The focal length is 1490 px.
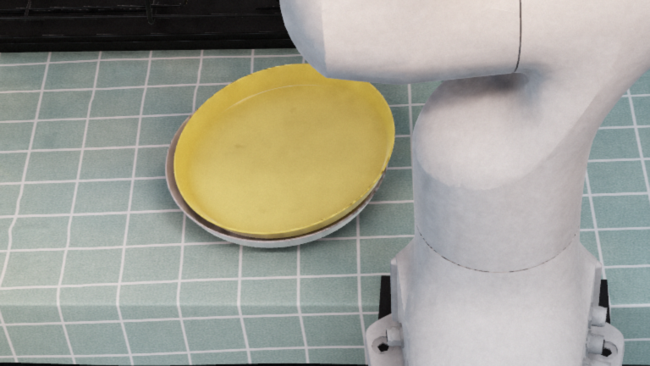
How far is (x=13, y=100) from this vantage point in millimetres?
1374

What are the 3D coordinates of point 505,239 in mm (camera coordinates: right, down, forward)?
(113, 35, 929)

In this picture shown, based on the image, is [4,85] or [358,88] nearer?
[358,88]

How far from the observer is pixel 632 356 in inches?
47.14

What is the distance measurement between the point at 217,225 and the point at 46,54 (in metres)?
0.31

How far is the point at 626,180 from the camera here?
1.25 meters

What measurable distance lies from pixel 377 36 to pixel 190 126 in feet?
1.58

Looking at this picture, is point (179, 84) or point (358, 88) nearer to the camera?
point (358, 88)

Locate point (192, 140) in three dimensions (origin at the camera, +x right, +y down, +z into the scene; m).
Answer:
(-0.113, -0.037, 1.271)

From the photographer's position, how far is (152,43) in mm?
1405

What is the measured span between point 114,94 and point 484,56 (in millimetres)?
615

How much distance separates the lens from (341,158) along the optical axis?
123.6cm

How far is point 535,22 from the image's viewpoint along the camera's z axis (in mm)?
810

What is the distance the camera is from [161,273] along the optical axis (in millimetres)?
1209

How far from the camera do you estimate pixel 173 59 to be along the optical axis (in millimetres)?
1401

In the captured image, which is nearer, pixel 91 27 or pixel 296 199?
pixel 296 199

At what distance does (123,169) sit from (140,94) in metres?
0.10
